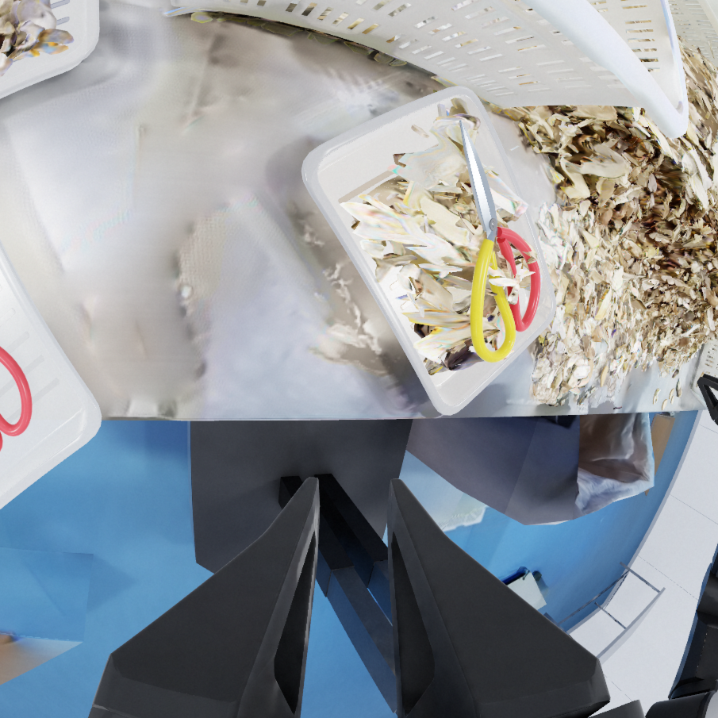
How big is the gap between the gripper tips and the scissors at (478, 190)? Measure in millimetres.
225 mm
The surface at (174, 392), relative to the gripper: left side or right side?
left
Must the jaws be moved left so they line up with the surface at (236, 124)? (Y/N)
Y
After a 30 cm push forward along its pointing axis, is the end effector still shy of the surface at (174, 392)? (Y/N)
N
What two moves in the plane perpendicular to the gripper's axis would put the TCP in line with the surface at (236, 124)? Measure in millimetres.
left 84 mm, up 136 mm
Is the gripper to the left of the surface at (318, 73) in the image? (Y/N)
N
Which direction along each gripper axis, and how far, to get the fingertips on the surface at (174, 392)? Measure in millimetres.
left 133 mm, down 56 mm, forward 153 mm
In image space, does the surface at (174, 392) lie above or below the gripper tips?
above
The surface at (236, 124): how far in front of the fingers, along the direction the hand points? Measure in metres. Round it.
0.21 m
